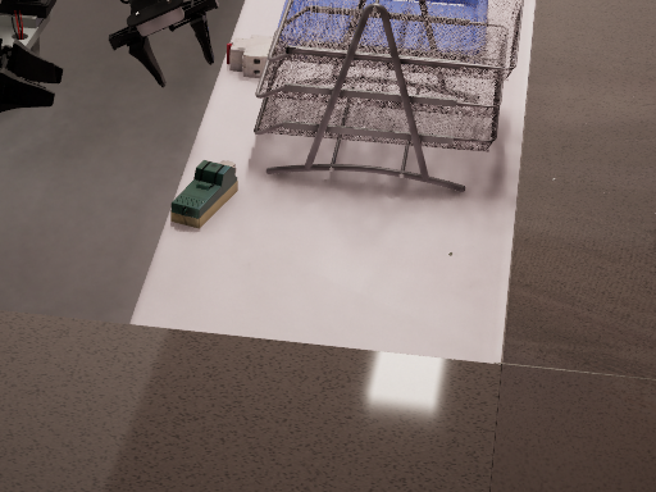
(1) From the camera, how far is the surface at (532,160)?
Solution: 2.72 meters
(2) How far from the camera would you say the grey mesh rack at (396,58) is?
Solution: 2.75 meters
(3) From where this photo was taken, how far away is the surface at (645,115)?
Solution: 2.85 meters
